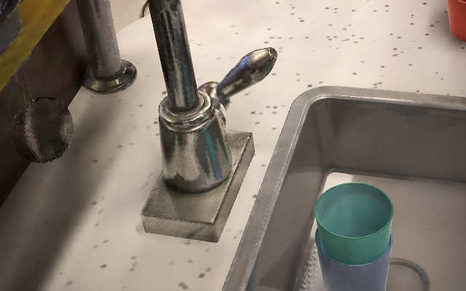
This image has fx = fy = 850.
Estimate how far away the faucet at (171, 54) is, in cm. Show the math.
Physical size ≈ 1.9 cm
Endpoints: (159, 57), (190, 50)
Size in pixels = √((190 − 159)² + (57 − 50)²) = 32 px
Distance = focal length × physical size / size in pixels = 850 × 1.9 / 32 = 50.5 cm
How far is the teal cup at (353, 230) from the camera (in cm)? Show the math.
Physical size ≈ 5.3 cm
Endpoints: (353, 182), (353, 264)
Size in pixels = 264 − 182 = 82 px
Distance = focal length × physical size / size in pixels = 850 × 5.3 / 82 = 54.9 cm
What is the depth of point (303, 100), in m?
0.640
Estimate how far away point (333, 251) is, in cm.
52.0
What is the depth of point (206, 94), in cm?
53.8
